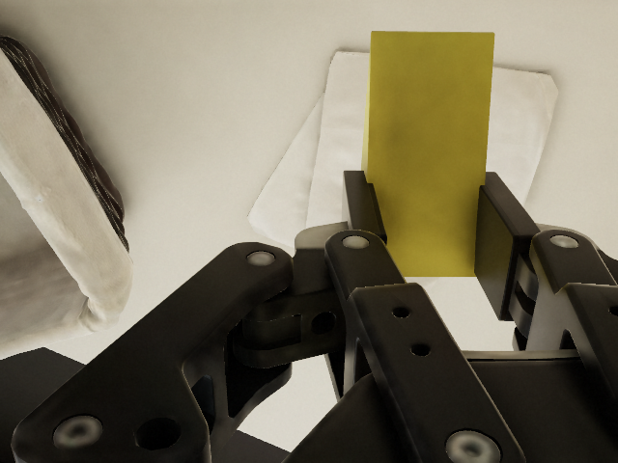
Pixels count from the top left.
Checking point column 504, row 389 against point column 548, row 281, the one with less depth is point column 504, row 389.
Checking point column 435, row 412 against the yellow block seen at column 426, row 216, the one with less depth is point column 435, row 412.
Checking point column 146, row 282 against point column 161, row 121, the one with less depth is point column 161, row 121.
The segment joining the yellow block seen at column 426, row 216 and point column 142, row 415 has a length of 9 cm.
